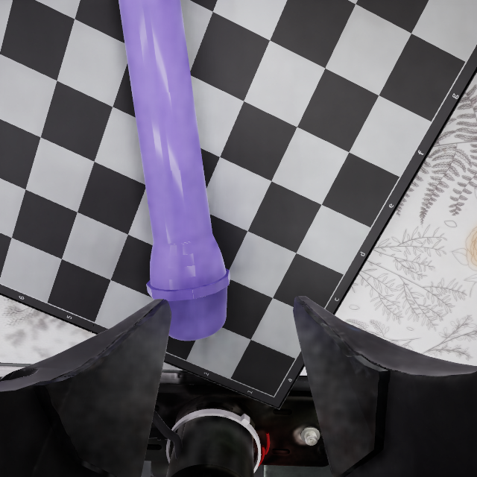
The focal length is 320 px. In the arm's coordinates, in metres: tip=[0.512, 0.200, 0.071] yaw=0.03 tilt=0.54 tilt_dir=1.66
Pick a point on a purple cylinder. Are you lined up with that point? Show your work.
Purple cylinder: at (179, 221)
Where the gripper would land: (236, 245)
Error right in the image ≈ -0.028 m
Error up in the image ≈ 0.025 m
Image right, in the arm's axes = (cos(yaw), sin(yaw)) = (cos(0.03), sin(0.03)) = (1.000, 0.030)
Image up, in the arm's axes = (-sin(yaw), cos(yaw)) = (-0.030, 1.000)
Move = error right · image right + error up · image up = -0.028 · (1.000, 0.030) + 0.025 · (-0.030, 1.000) = (-0.029, 0.024) m
New position = tip + move = (0.512, 0.200) + (-0.029, 0.024) = (0.483, 0.224) m
Length of the move = √((-0.029)² + 0.024²) = 0.038 m
Lined up (within 0.02 m)? 0.038 ≥ 0.02, so no
